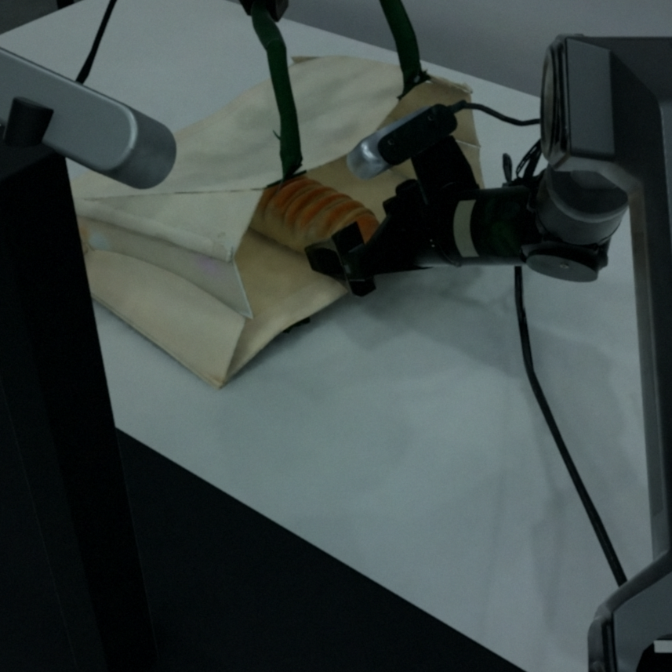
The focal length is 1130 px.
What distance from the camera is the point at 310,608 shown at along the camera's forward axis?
60.3 cm

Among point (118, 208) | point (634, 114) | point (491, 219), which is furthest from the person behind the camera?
point (118, 208)

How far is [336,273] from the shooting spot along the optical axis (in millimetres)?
894

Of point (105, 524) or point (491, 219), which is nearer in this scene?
point (105, 524)

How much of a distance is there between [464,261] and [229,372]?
0.197 meters

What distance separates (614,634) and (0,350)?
24.9 centimetres

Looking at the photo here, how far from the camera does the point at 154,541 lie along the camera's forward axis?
64.1 centimetres

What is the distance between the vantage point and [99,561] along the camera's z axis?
1.652 ft

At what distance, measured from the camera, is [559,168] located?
0.516 metres

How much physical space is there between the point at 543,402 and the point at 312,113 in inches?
13.89

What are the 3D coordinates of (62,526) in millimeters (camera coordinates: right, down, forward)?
(-117, 82, 490)

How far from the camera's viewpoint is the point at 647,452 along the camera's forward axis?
0.431m

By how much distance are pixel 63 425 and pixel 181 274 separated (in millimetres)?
437

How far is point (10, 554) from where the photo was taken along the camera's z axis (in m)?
0.635

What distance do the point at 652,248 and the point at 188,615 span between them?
32.0 centimetres

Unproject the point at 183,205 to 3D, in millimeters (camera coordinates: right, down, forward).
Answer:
(-114, -98, 846)

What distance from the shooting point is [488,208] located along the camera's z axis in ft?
2.598

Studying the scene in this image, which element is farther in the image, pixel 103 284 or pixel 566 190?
pixel 103 284

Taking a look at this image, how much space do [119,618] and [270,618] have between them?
94 mm

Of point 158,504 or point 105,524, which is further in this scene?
point 158,504

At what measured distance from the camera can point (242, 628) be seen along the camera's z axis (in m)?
0.594

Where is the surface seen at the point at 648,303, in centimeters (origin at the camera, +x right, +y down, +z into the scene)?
(12.0, -1.3, 42.8)

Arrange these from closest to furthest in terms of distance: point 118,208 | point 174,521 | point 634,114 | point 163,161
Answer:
1. point 163,161
2. point 634,114
3. point 174,521
4. point 118,208
